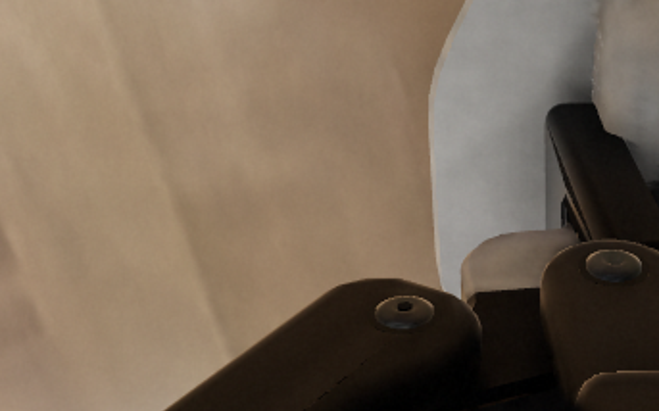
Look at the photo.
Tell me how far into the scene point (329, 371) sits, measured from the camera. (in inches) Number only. 4.3
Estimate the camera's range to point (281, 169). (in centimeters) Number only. 22.7
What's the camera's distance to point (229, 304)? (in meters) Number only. 0.238
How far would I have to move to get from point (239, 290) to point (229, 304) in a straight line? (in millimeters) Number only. 3
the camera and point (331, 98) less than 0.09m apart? no
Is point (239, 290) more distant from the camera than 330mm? no
